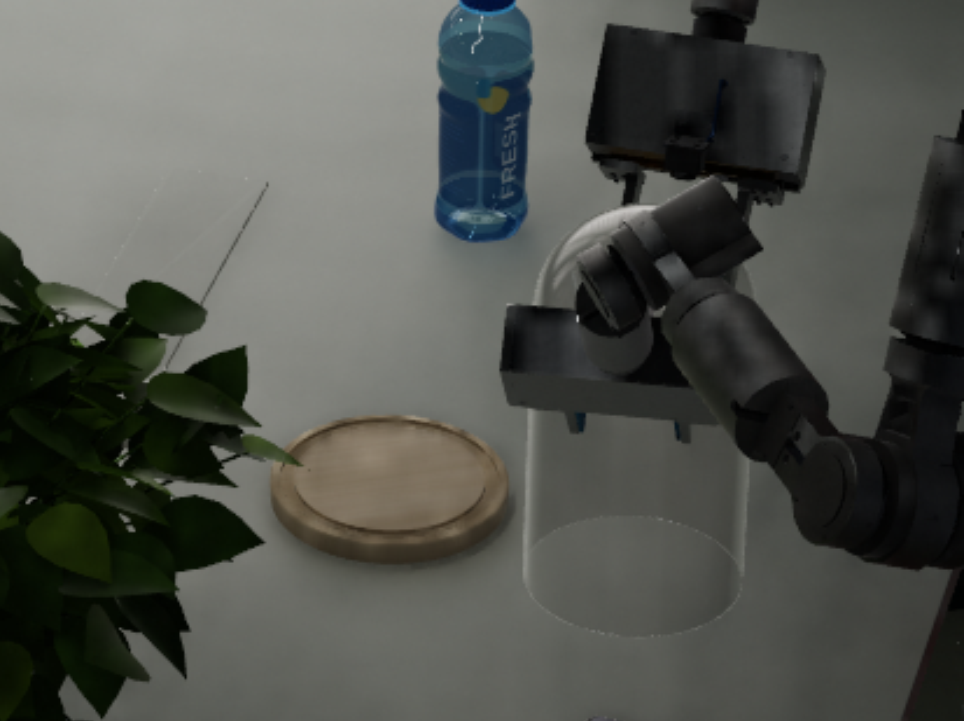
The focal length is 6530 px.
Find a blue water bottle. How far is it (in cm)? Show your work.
Position in the image: (470, 54)
Edges: (439, 120), (529, 122)
Apparent size = √((529 − 439)² + (122 − 120)²) = 90 px
True size ≈ 6.6 cm
Distance from the camera = focal length × true size / apparent size = 6530 × 6.6 / 90 = 478.9 cm
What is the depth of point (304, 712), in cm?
426.3
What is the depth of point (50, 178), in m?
4.87
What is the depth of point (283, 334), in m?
4.67
